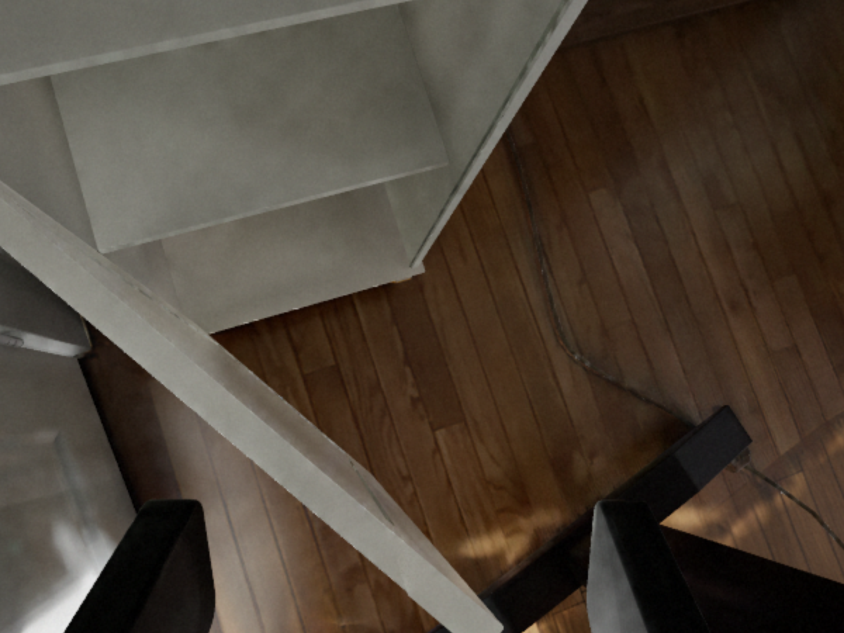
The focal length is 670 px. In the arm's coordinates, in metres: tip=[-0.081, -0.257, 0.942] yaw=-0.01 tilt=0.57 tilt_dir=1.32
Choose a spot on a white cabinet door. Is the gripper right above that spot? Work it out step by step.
White cabinet door: at (404, 552)
Where the gripper would land: (330, 425)
Gap right in the picture ~ 0.022 m
Gap up in the picture ~ -0.038 m
Picture right, in the arm's axes = (cos(yaw), sin(yaw)) = (cos(-0.01), sin(-0.01)) = (1.000, -0.010)
Picture up, in the arm's axes = (-sin(yaw), cos(yaw)) = (0.010, 1.000)
Move = gap right * picture right + gap up * picture up = 0.022 * (1.000, -0.010) + (-0.038) * (0.010, 1.000) = (0.022, -0.038) m
Target = tip + move = (-0.081, -0.257) + (0.022, -0.038) = (-0.059, -0.295) m
Length of the move = sqrt(0.022**2 + (-0.038)**2) = 0.044 m
Lined up (within 0.02 m)? 0.044 >= 0.02, so no
